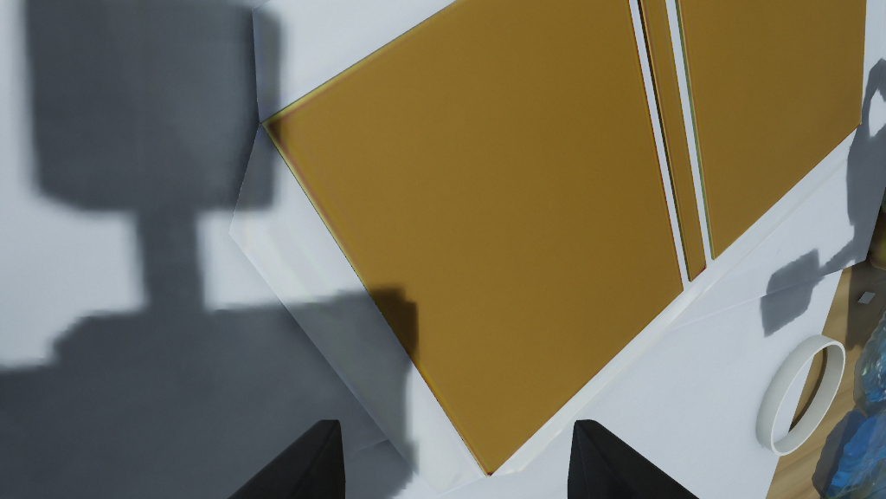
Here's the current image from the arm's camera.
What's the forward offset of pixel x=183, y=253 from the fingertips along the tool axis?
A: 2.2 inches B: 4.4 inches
A
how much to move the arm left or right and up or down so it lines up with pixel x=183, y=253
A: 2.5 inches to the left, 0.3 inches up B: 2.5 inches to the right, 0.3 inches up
A
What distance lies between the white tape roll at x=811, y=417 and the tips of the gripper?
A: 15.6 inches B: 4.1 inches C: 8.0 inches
A
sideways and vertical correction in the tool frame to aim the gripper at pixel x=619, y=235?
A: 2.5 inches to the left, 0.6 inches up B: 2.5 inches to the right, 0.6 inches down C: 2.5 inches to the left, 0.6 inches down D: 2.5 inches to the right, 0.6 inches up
B
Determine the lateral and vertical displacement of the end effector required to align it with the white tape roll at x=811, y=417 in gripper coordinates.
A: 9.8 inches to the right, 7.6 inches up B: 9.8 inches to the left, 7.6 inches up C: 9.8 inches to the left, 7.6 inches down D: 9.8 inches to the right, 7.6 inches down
D
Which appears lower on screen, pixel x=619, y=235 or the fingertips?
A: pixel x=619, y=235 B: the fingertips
B
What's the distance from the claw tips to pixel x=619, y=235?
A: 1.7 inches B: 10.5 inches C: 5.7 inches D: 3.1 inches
C
